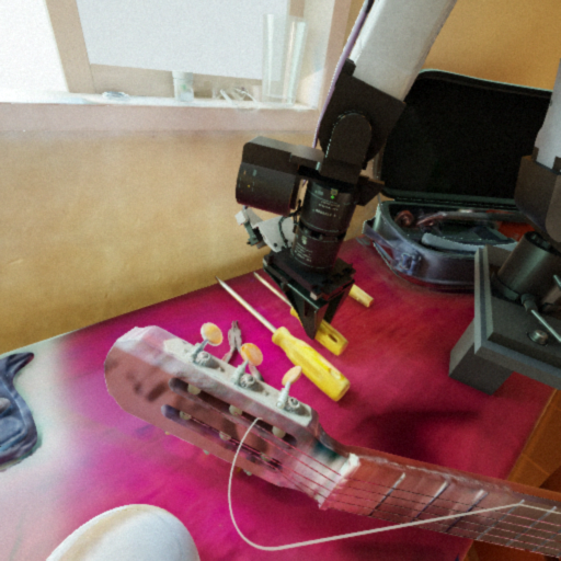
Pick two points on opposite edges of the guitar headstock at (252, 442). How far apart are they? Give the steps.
True size ≈ 34.4 cm
Endpoints: (106, 383), (505, 546)
Size in pixels = √((505 − 106)² + (546 − 383)²) = 431 px
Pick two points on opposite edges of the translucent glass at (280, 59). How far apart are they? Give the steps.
True size ≈ 6.3 cm
Endpoints: (262, 59), (302, 60)
Size in pixels = √((302 − 262)² + (60 − 59)²) = 40 px
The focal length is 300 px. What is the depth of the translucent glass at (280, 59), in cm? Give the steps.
Distance = focal length × true size / size in pixels = 300 × 6.3 / 40 = 47.2 cm
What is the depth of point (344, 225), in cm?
31.8
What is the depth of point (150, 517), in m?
0.19
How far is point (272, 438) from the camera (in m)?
0.21
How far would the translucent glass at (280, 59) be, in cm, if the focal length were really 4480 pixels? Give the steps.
Distance = focal length × true size / size in pixels = 4480 × 6.3 / 40 = 705.6 cm
